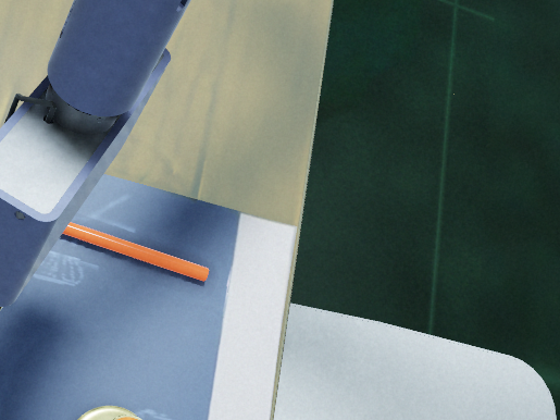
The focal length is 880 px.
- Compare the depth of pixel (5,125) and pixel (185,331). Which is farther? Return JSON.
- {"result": "pixel (185,331)"}
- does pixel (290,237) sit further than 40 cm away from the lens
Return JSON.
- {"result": true}
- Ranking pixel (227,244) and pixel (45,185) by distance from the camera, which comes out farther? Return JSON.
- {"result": "pixel (227,244)"}
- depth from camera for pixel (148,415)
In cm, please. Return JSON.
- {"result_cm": 68.3}
